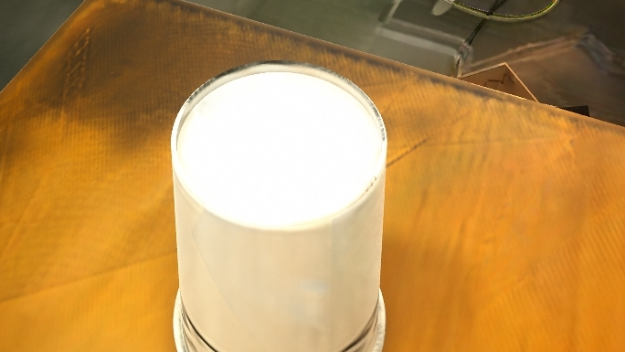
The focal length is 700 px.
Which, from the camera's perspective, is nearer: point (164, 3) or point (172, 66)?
point (172, 66)

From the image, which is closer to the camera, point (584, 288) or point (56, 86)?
point (584, 288)

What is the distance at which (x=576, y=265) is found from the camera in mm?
258

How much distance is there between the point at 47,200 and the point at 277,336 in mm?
128

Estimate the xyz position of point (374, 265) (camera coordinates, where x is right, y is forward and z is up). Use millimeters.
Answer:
(17, 188, -24)

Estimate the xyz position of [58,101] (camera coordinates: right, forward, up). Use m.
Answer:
(-0.107, 0.297, 0.031)

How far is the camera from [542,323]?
24.4 cm

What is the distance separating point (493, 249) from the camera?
10.28 inches

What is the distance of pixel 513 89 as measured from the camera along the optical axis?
1132 mm

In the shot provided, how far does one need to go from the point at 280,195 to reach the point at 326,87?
3.6 centimetres

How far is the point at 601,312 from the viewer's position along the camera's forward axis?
0.25 metres

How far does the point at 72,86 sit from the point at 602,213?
8.84 inches

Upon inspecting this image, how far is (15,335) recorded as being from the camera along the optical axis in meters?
0.23

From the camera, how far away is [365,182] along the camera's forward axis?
16.2 centimetres

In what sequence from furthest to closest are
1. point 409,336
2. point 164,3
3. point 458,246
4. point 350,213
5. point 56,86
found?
point 164,3 → point 56,86 → point 458,246 → point 409,336 → point 350,213

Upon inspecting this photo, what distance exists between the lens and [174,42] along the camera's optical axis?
1.055ft

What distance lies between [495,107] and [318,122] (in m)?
0.15
